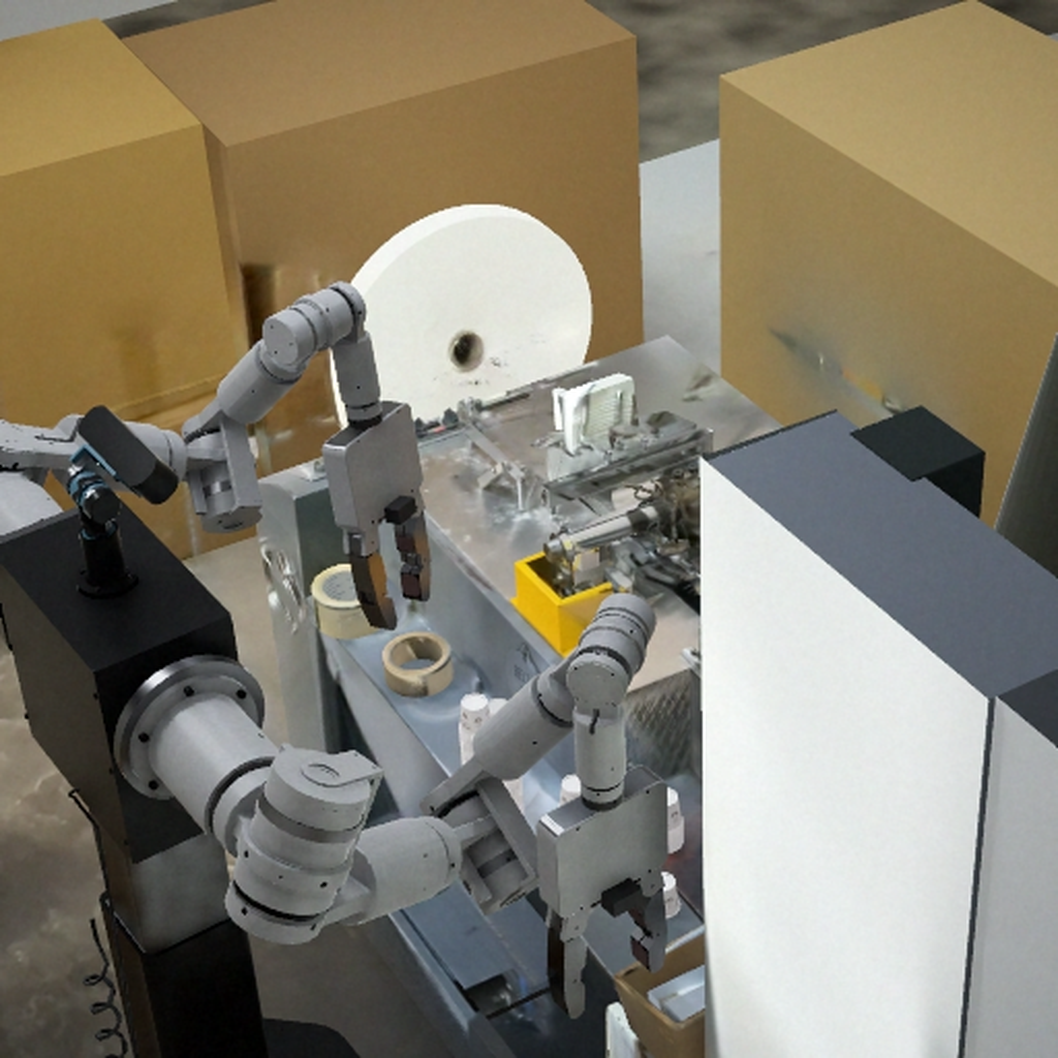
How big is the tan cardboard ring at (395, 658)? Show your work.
True span ~ 9.9 cm
Edge pixels: (384, 665), (452, 665)
Apparent span = 452 - 384 = 68 px
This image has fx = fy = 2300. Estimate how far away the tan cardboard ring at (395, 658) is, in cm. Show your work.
Depth = focal length * true span / apparent span = 2300 * 9.9 / 68 = 334.9 cm
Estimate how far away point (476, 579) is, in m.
3.24
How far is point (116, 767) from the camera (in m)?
2.52
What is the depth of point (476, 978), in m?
3.58
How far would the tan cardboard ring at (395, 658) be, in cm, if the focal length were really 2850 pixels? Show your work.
Depth = focal length * true span / apparent span = 2850 * 9.9 / 68 = 414.9 cm
